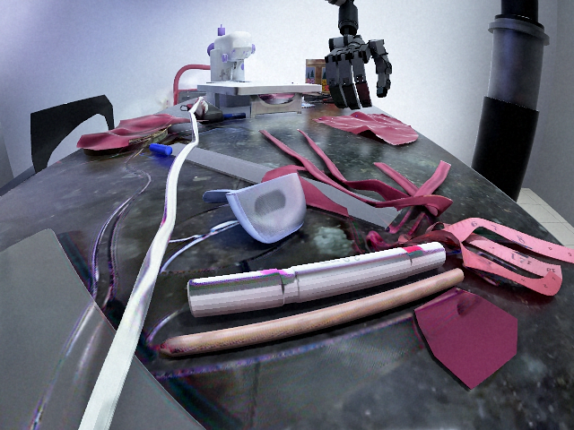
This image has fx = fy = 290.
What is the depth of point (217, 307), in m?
0.124
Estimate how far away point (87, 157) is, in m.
0.375
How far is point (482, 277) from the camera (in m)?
0.153
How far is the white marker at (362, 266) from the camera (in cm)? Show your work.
Actual span ≈ 1.7 cm
Endpoints: (360, 255), (366, 288)
Span in pixels = √((366 - 360)² + (288 - 255)²) = 34 px
Depth = focal length × actual span / span in pixels = 290 × 1.7 / 34 = 14.5 cm
